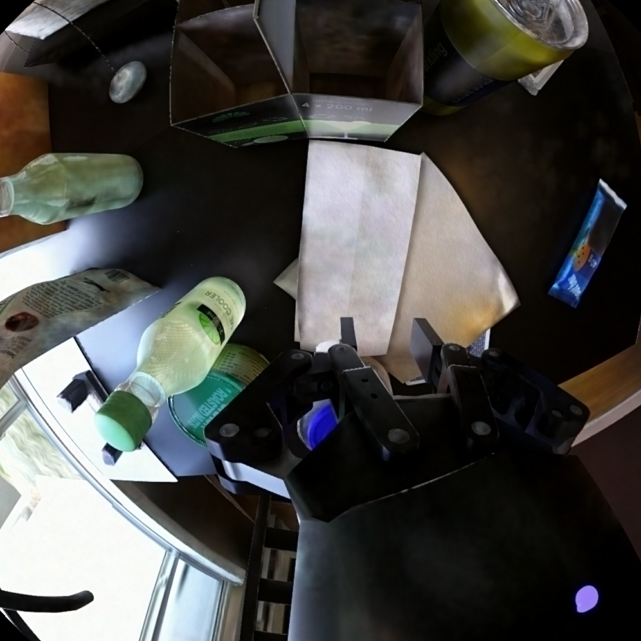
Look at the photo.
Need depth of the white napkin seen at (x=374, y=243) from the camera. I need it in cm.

21.9

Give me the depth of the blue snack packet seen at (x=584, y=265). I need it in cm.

20.6

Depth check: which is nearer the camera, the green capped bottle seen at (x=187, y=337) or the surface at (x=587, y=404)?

green capped bottle seen at (x=187, y=337)

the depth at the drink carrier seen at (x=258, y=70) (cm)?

15.1

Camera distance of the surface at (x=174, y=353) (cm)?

14.8

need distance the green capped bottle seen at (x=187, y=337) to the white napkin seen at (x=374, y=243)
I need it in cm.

14.8

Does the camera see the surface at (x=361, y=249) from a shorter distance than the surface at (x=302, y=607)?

Nope.

